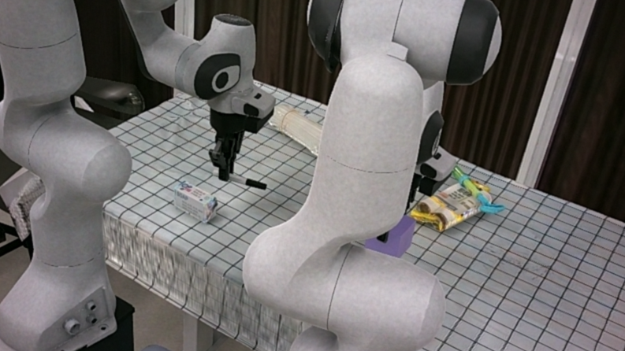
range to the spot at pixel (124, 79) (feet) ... 8.6
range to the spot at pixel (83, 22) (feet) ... 9.2
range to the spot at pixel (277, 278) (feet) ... 2.9
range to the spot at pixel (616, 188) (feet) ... 6.1
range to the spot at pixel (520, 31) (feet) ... 5.6
